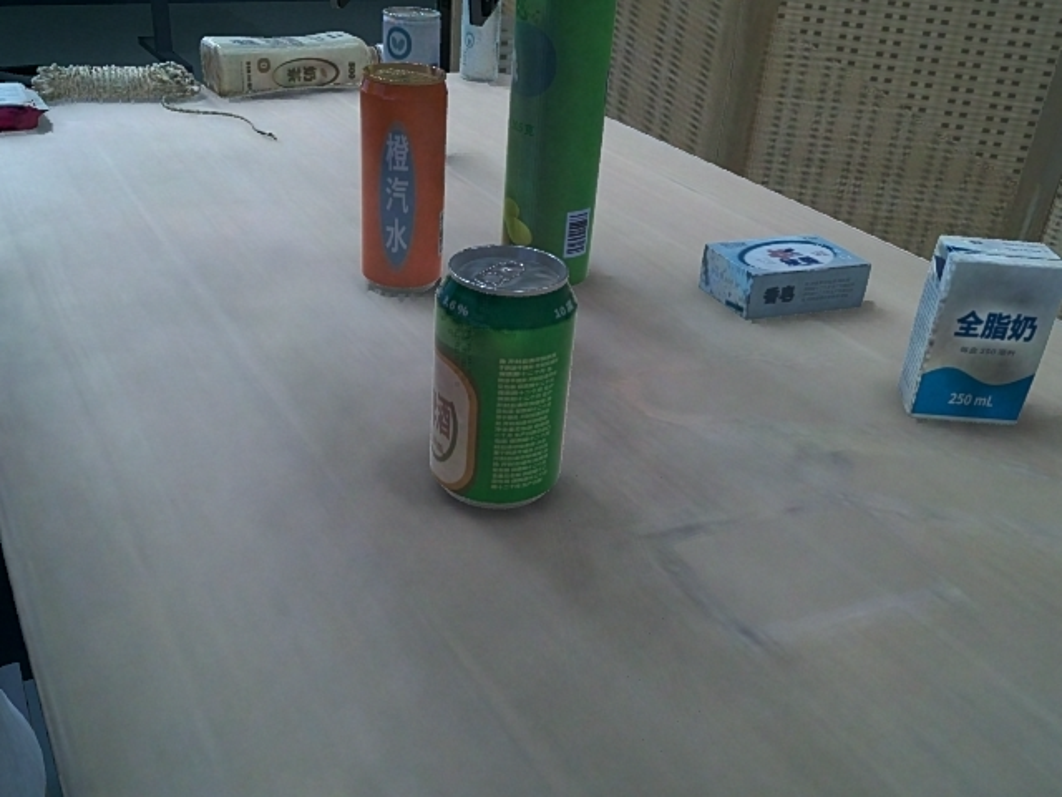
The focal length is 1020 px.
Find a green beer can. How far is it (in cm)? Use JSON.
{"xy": [505, 412], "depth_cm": 46.5}
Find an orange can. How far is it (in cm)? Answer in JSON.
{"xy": [407, 160], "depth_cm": 65.9}
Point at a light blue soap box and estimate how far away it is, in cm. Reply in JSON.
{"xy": [825, 281], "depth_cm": 72.2}
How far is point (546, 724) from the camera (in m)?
0.381
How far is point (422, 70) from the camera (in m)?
0.681
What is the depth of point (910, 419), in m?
0.607
